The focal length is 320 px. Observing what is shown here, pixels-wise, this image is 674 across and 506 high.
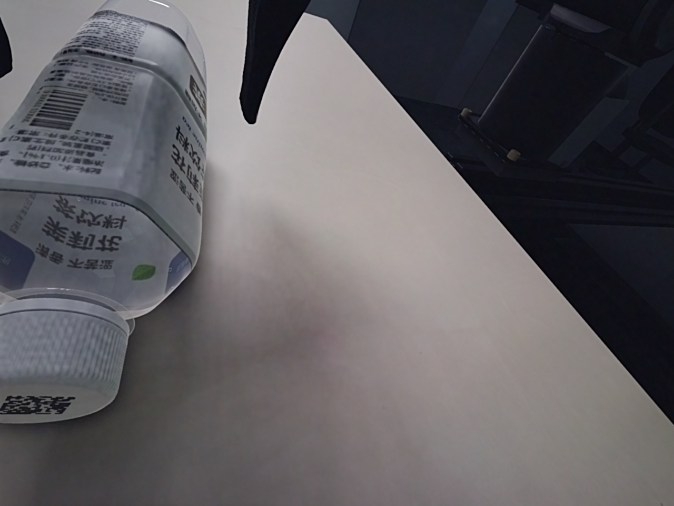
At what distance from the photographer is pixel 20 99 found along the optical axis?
0.179 meters

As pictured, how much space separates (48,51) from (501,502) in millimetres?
357

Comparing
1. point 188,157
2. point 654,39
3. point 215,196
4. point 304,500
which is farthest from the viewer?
point 654,39

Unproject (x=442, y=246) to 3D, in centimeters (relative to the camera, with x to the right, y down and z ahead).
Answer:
(7.0, -0.4, 21.5)

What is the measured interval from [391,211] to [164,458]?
179mm

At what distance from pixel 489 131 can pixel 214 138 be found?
0.754 ft

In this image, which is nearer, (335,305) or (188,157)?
(188,157)

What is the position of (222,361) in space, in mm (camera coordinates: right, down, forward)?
(-42, 40, 121)

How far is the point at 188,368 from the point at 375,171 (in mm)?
192

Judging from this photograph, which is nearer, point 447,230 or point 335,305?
point 335,305

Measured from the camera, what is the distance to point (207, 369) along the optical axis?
0.117 m

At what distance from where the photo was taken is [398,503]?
0.108m

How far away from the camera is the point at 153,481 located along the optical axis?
0.304ft

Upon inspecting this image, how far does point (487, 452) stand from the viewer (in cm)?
13.0

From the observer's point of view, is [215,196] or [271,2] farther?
[215,196]

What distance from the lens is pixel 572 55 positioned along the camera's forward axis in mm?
231

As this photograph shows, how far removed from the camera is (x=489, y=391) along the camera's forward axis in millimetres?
150

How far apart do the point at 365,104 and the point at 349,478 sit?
33.0 centimetres

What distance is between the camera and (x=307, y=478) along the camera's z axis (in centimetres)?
10.5

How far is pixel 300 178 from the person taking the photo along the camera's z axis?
8.45 inches

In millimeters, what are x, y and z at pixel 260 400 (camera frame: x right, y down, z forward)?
(-27, 53, 116)

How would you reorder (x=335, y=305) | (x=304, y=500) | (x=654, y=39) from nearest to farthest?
(x=304, y=500), (x=335, y=305), (x=654, y=39)

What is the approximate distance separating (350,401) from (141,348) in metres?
0.079
